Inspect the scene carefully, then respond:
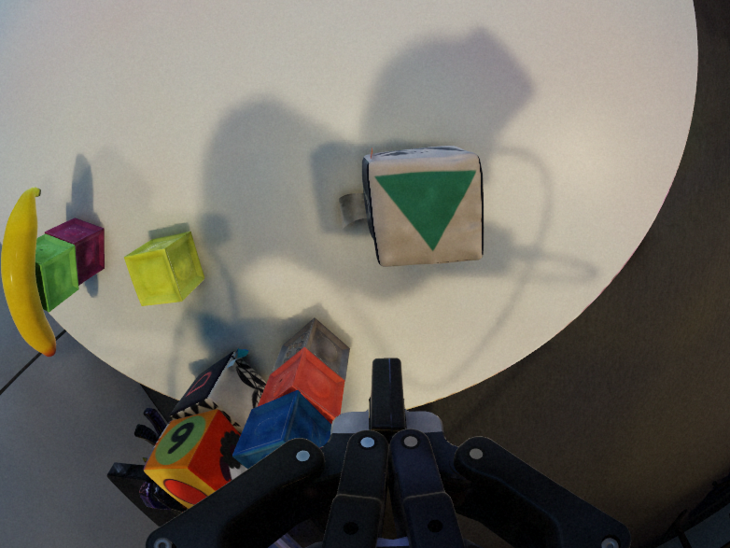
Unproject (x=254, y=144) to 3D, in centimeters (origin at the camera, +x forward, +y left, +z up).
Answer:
(29.9, 10.0, 11.7)

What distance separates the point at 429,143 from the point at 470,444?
260mm

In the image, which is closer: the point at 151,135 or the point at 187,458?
the point at 187,458

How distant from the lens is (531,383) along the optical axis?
4.351ft

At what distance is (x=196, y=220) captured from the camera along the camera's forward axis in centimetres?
33.0

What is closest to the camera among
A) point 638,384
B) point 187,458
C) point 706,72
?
point 187,458

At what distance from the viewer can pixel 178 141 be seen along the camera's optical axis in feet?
0.98

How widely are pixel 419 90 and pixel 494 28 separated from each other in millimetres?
91

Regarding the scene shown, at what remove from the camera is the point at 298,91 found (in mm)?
279

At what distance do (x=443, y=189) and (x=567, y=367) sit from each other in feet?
4.57

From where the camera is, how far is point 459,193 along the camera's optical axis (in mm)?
231

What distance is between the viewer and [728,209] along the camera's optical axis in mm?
957

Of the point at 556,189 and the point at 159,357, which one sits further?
the point at 159,357

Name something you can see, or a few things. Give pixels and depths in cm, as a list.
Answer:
- yellow banana [26,229]: 21.5 cm
- grey block [335,358]: 35.2 cm
- maroon block [86,245]: 31.3 cm
- yellow-green block [161,260]: 29.6 cm
- red block [299,369]: 29.1 cm

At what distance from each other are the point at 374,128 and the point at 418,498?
281 mm

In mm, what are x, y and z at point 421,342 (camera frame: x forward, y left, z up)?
(376, -60, -73)

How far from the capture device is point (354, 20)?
251 mm

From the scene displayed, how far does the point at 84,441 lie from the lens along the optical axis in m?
1.00
